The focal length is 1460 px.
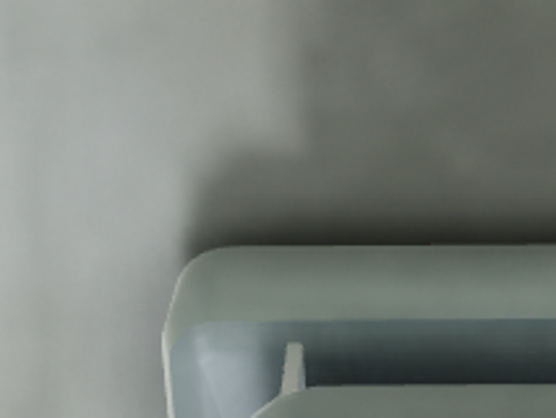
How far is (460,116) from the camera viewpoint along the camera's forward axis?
0.296 ft

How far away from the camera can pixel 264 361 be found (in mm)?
89

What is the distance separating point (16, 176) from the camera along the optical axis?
9.6 cm

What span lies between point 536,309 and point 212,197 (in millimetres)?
22

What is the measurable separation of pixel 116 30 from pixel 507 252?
2.8 centimetres

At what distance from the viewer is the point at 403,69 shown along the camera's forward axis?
0.089m

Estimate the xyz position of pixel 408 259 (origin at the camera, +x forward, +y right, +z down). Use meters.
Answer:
(0.092, 0.008, 0.003)

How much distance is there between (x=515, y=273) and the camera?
0.090m

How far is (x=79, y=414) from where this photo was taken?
10.5cm

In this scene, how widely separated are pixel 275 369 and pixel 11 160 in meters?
0.022

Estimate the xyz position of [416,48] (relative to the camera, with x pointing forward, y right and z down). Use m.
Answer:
(0.088, 0.008, -0.010)

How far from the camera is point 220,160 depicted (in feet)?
0.307

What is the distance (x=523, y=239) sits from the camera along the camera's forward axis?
0.094 meters

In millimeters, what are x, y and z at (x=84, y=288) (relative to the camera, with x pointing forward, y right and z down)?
(100, -13, 5)

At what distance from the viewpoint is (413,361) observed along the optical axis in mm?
88
